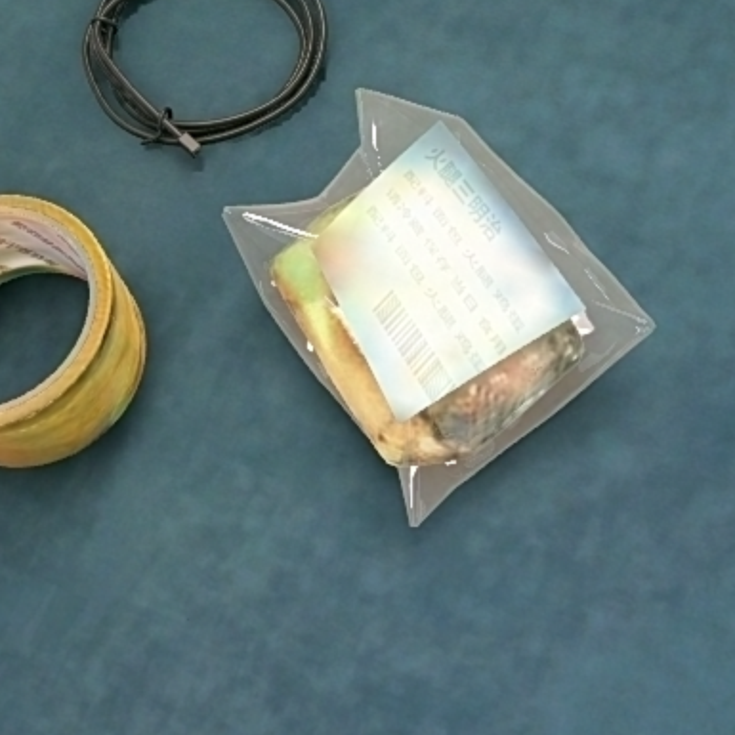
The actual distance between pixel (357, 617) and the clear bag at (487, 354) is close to 4.1 inches.
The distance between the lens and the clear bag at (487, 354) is 12.0 inches.
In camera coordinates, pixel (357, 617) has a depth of 12.7 inches.
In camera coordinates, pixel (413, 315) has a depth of 12.1 inches.
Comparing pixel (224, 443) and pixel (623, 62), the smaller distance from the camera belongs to pixel (224, 443).
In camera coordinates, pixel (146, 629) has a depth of 12.7 inches.
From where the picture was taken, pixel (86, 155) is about 15.2 inches away.
